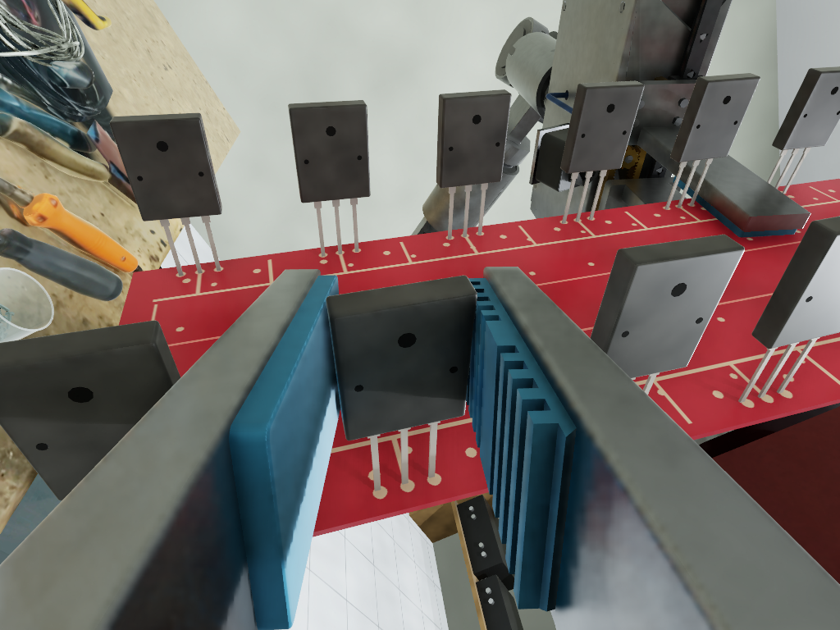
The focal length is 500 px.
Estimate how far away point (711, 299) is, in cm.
8.6
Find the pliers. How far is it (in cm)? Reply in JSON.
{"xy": [16, 128], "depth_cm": 44.9}
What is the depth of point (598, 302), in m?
0.146
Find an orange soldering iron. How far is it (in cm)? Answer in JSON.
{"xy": [80, 231], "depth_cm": 46.0}
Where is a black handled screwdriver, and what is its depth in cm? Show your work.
Location: (24, 253)
Endpoints: (52, 281), (64, 251)
Size in the image = sqrt((64 - 52)^2 + (281 - 251)^2) = 32 px
Physical size ≈ 2.7 cm
Depth = focal length * physical size / size in the image = 500 * 2.7 / 32 = 42.2 cm
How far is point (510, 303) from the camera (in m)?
0.065
